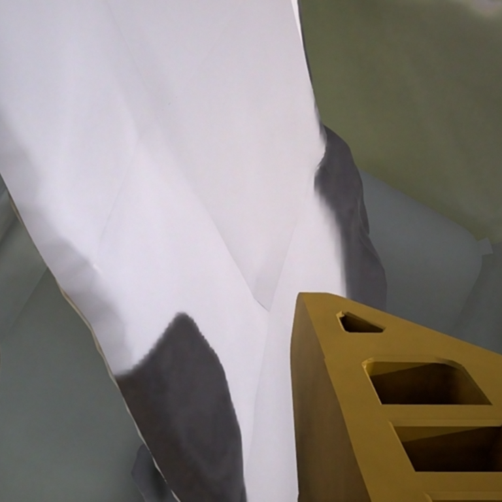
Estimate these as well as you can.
pixel column 48, row 473 range from camera ... 8.9 inches
jaw tips to pixel column 123, row 20 forward along the tool axis ... 0.9 inches
pixel column 136, row 48 separation from fingertips ... 1.5 inches
pixel column 48, row 473 lateral side vs the fingertips ... left
pixel column 123, row 20 lateral position vs fingertips ... 0.1 inches left
